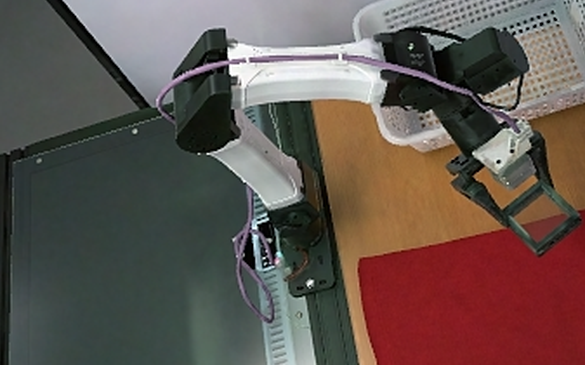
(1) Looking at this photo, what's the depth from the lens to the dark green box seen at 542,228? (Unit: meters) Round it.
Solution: Estimated at 1.2m.
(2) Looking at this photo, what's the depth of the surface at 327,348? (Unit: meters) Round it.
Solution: Estimated at 1.4m.
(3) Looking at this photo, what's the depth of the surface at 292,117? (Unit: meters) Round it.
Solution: Estimated at 1.6m.
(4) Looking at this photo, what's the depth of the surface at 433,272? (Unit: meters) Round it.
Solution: Estimated at 1.4m.
